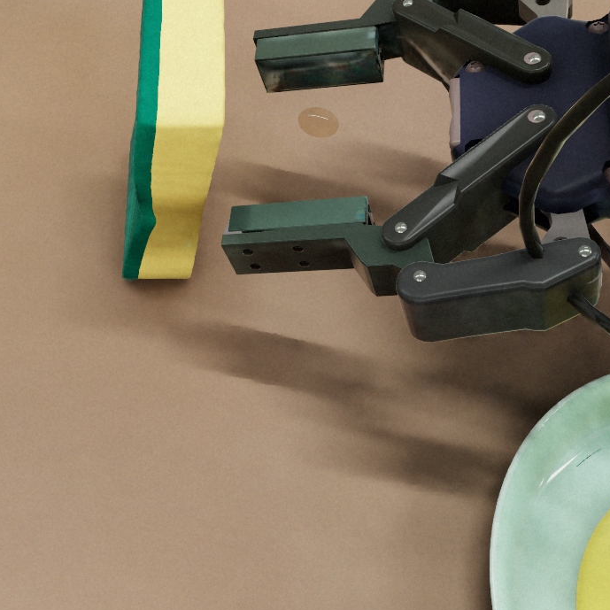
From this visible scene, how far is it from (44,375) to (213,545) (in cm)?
8.7

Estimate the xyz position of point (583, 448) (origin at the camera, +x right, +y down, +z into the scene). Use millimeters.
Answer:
(104, 53, 357)

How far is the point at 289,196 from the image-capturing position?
40.7 centimetres

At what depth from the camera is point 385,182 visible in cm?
42.0

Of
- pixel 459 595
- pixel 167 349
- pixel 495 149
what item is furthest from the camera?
pixel 167 349

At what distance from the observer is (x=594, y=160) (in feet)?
0.960

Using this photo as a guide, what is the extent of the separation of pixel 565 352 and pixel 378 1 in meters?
0.158

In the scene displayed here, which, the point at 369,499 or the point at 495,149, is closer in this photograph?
the point at 495,149

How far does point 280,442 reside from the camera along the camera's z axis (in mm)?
345

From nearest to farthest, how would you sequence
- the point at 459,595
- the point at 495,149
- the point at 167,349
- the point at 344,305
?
the point at 495,149 < the point at 459,595 < the point at 167,349 < the point at 344,305

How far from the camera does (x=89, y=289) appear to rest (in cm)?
36.6

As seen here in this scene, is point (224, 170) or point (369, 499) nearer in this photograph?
point (369, 499)

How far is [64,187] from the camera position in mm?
391

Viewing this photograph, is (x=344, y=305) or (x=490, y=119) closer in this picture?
(x=490, y=119)

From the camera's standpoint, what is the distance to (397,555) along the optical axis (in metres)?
0.329

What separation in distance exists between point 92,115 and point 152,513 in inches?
7.22

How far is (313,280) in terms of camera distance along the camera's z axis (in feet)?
1.264

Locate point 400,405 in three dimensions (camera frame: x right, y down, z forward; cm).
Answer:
(3.6, 3.8, 36.1)

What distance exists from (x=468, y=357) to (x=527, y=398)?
2.7cm

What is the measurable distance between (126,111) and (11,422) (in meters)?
0.155

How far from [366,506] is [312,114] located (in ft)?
0.614

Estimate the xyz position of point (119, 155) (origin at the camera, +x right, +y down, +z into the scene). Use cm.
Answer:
(-8.0, -6.4, 40.4)

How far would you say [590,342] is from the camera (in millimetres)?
391
